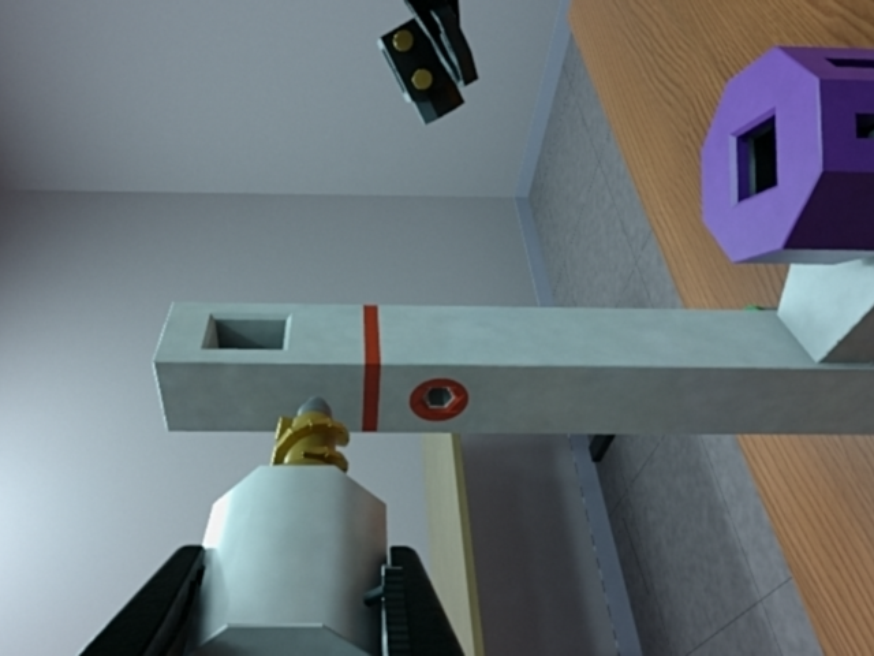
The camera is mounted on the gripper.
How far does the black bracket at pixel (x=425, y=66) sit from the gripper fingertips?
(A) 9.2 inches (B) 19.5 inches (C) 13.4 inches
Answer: C
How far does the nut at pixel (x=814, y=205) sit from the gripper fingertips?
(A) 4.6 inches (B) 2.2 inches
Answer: A
